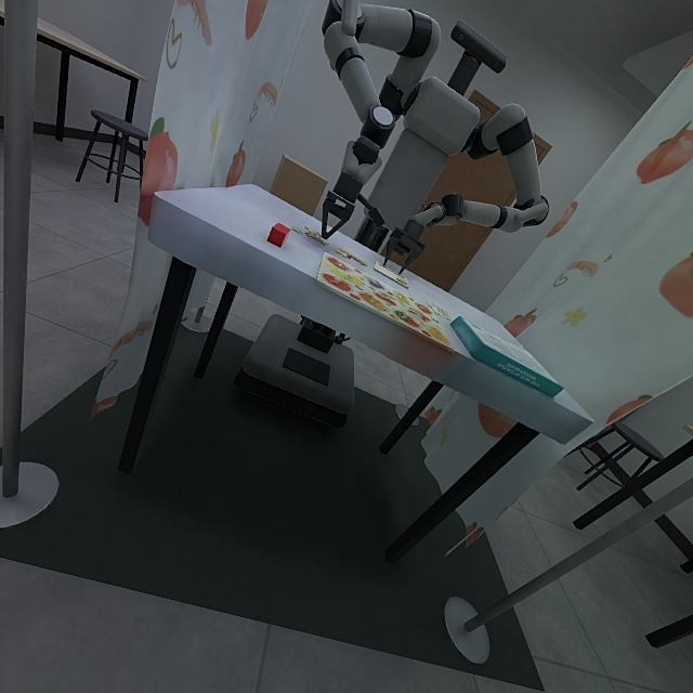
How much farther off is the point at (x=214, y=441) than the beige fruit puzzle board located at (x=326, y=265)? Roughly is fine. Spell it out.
Seventeen inches

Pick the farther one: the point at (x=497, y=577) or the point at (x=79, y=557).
The point at (x=497, y=577)

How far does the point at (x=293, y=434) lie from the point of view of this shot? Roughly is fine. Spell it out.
Forty-nine inches

